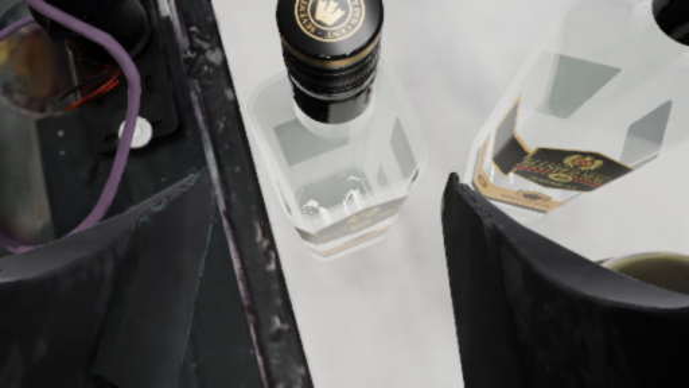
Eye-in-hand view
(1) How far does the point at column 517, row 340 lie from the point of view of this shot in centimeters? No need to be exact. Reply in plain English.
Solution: Depth: 9 centimetres.
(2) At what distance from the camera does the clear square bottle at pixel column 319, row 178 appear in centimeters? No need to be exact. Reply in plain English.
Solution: 21 centimetres or so.
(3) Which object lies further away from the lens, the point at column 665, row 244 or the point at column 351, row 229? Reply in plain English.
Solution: The point at column 665, row 244, it's more distant.
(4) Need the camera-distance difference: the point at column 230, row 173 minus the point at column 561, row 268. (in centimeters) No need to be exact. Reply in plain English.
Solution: About 35 centimetres further away.
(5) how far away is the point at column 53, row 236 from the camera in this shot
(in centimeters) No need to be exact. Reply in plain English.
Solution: 41 centimetres, roughly.
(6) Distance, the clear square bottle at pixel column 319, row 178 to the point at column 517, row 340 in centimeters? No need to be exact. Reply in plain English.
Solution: I get 12 centimetres.
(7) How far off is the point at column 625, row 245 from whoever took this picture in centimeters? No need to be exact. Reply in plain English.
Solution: That's 40 centimetres.
